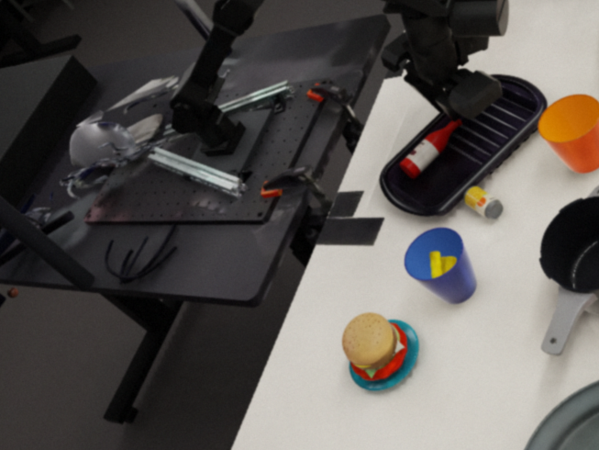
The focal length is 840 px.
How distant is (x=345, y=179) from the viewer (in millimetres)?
1322

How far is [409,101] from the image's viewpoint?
135.3 cm

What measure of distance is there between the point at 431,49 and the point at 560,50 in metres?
0.27

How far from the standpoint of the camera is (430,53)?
108.5cm

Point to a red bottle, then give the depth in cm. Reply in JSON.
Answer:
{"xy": [438, 138], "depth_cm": 121.7}

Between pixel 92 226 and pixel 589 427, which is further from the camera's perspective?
pixel 92 226

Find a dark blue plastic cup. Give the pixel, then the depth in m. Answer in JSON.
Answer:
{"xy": [462, 275], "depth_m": 1.009}

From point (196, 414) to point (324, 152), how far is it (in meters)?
1.15

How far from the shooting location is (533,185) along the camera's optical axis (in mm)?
1107

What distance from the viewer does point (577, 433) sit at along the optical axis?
0.86 m

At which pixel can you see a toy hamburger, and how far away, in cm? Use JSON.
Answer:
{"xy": [365, 345], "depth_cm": 100.7}

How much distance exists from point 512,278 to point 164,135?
0.78 meters

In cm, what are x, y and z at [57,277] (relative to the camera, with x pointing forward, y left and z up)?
(153.9, 44.4, -9.7)

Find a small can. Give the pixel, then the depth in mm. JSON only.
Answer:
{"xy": [473, 198], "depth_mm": 1111}

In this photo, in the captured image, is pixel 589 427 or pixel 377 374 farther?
pixel 377 374

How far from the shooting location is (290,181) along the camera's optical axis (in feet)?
4.25

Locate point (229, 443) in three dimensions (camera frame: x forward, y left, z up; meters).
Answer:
(2.131, 0.178, -0.555)

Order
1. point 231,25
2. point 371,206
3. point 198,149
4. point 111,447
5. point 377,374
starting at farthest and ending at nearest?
1. point 111,447
2. point 198,149
3. point 371,206
4. point 231,25
5. point 377,374

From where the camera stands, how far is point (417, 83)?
1.17 metres

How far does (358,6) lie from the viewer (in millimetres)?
3062

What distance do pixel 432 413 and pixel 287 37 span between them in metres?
0.89

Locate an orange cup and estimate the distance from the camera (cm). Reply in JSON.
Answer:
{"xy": [560, 127], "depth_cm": 108.1}
